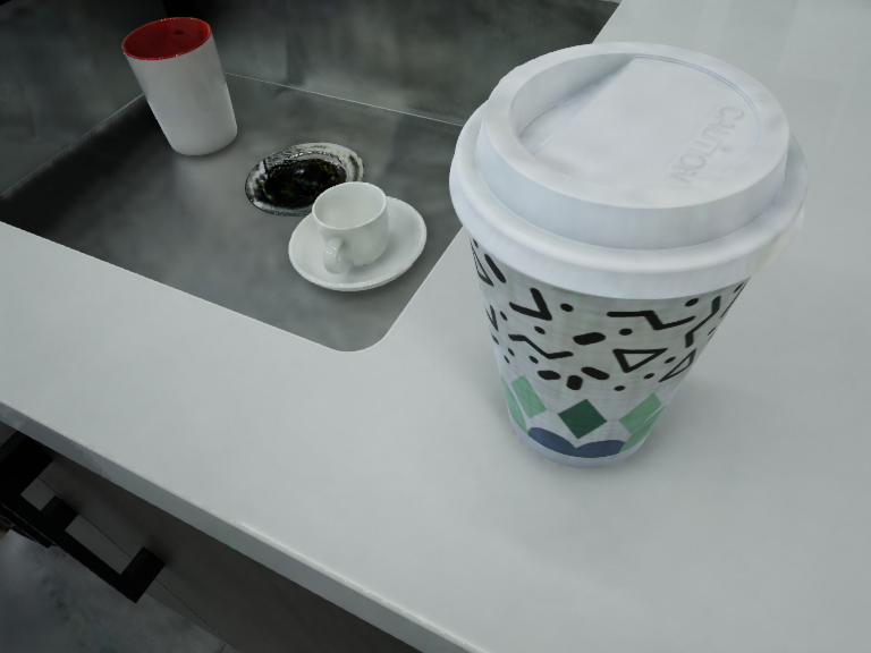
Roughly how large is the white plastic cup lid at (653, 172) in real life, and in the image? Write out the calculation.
Physical size ≈ 8.6 cm
Endpoints: (456, 148), (807, 192)
Size in the image = √((807 − 456)² + (192 − 148)²) = 354 px
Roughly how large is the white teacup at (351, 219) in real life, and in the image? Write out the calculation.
Physical size ≈ 7.3 cm
Endpoints: (344, 183), (362, 266)
Size in the image = √((362 − 344)² + (266 − 183)²) = 85 px
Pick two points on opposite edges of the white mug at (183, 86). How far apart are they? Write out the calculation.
Physical size ≈ 8.0 cm
Endpoints: (146, 98), (223, 74)
Size in the image = √((223 − 146)² + (98 − 74)²) = 81 px
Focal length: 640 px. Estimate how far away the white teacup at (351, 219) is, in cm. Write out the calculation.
Depth = focal length × physical size / size in the image = 640 × 7.3 / 85 = 55.0 cm
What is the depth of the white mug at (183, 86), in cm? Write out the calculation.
Depth = focal length × physical size / size in the image = 640 × 8.0 / 81 = 63.2 cm
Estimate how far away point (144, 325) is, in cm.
30.4
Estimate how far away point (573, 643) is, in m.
0.203
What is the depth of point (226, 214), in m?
0.629
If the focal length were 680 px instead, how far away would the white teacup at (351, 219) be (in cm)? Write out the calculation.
Depth = focal length × physical size / size in the image = 680 × 7.3 / 85 = 58.4 cm
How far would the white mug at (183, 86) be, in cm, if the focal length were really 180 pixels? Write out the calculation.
Depth = focal length × physical size / size in the image = 180 × 8.0 / 81 = 17.8 cm
